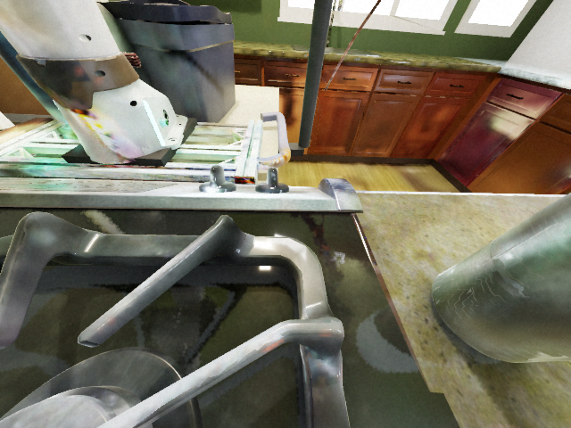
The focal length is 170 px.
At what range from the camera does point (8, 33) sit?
0.203 meters

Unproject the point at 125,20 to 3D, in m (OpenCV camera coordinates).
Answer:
(-0.321, -0.389, 0.350)

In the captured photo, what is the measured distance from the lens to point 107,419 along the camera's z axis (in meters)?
0.065

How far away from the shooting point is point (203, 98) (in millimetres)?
456

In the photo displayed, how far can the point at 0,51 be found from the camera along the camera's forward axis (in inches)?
12.77

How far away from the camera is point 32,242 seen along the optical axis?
0.088 m

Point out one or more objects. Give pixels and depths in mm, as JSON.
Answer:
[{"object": "stove knob", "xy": [273, 176], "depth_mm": 211}, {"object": "stove grate", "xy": [323, 364], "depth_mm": 78}]

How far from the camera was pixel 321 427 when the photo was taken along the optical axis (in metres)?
0.068

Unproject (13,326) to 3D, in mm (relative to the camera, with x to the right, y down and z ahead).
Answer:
(-102, 42, 65)

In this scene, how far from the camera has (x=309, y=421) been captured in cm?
7.2

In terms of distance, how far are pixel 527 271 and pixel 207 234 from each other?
0.148 meters

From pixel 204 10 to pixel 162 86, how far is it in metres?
0.189

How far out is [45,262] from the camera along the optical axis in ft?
0.291

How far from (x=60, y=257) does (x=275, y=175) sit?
0.179 m

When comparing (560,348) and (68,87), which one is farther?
(68,87)

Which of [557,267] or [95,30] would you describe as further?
[95,30]

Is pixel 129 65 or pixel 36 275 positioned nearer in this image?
pixel 36 275

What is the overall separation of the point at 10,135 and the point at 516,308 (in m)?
0.780
